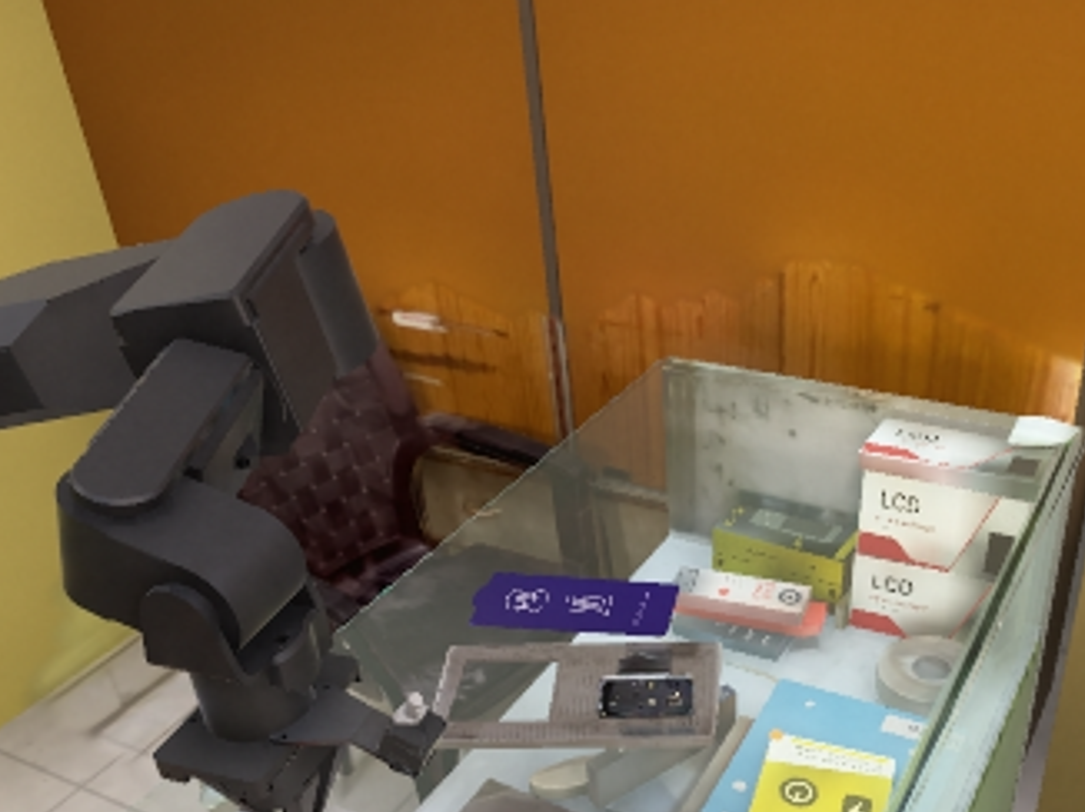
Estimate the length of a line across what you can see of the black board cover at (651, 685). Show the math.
Real size ≈ 6.6 cm
Edges: (599, 691), (691, 681)
Size in pixels = √((691 - 599)² + (691 - 681)²) = 93 px
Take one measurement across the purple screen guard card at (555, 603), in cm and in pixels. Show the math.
Real size ≈ 16.2 cm
Edges: (473, 598), (671, 610)
Size in pixels = √((671 - 473)² + (610 - 598)²) = 198 px
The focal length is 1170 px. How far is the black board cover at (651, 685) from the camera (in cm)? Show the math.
Depth = focal length · real size / size in pixels = 1170 · 6.6 / 93 = 83.0 cm
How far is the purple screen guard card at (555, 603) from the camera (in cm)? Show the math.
Depth = focal length · real size / size in pixels = 1170 · 16.2 / 198 = 95.7 cm
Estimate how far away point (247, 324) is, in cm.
65.0
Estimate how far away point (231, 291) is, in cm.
64.0
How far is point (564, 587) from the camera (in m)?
0.95
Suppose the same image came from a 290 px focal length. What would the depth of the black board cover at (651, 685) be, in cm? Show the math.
Depth = focal length · real size / size in pixels = 290 · 6.6 / 93 = 20.6 cm
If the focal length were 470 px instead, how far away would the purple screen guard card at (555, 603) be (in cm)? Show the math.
Depth = focal length · real size / size in pixels = 470 · 16.2 / 198 = 38.5 cm
